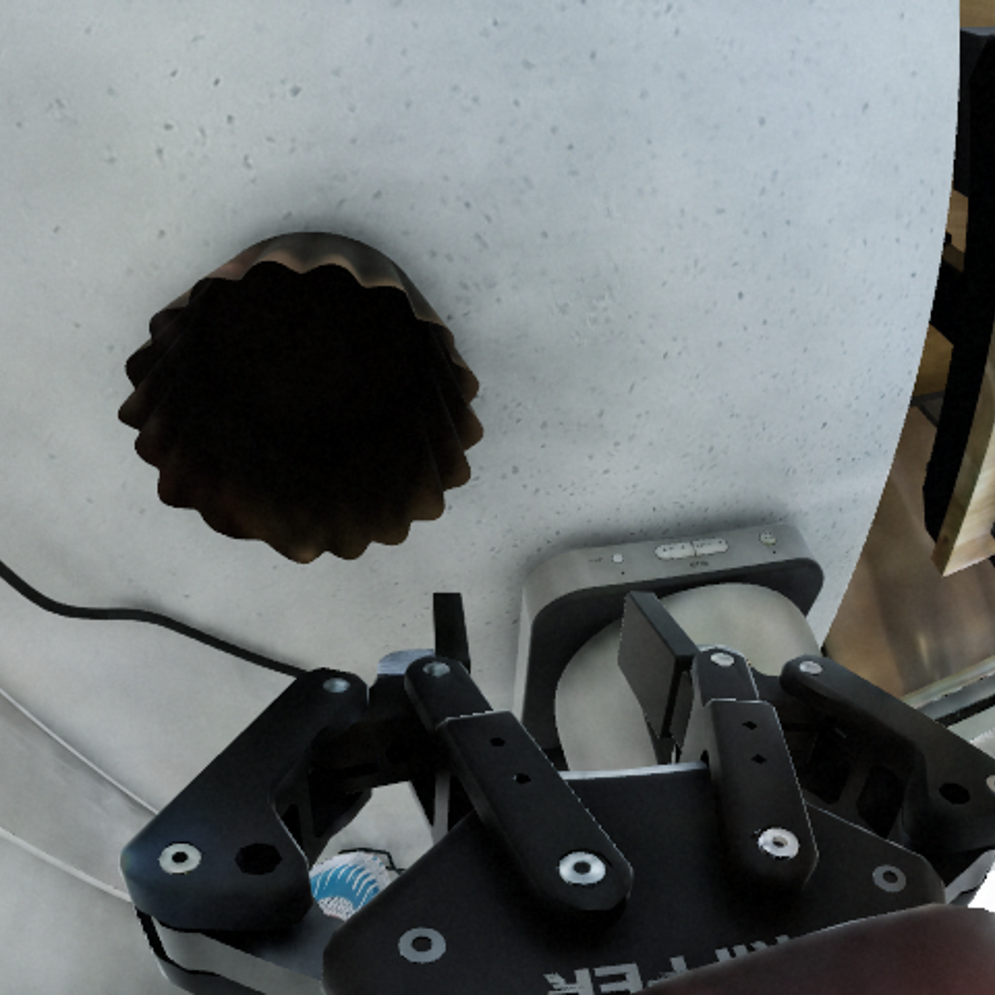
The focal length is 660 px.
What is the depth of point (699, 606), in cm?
28.9
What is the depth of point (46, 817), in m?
0.44
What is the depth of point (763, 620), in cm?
27.8
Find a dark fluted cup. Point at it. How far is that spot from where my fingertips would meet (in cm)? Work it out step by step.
Where the fingertips would meet: pixel (541, 624), depth ~ 16.6 cm
Dark fluted cup: pixel (328, 444), depth ~ 28.0 cm
Forward = object depth - fingertip depth = 28.0 - 16.6 = 11.4 cm
Right of the fingertips ~ -6.9 cm
Down from the fingertips ~ -5.6 cm
Straight-line distance = sqrt(forward**2 + right**2 + down**2) = sqrt(11.4**2 + (-6.9)**2 + (-5.6)**2) = 14.5 cm
